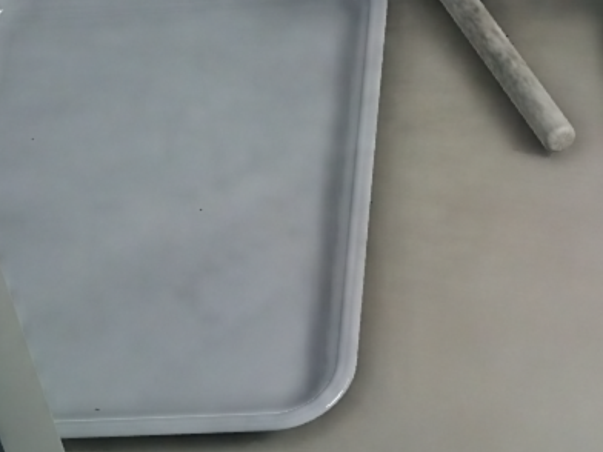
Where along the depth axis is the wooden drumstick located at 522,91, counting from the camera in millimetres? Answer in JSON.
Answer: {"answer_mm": 1061}
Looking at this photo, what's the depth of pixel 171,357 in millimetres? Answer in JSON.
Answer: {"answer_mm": 1012}
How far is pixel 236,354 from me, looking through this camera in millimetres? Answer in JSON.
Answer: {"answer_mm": 1007}
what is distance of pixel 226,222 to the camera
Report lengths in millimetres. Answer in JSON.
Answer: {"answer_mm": 1055}
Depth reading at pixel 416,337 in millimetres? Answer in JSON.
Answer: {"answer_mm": 1001}
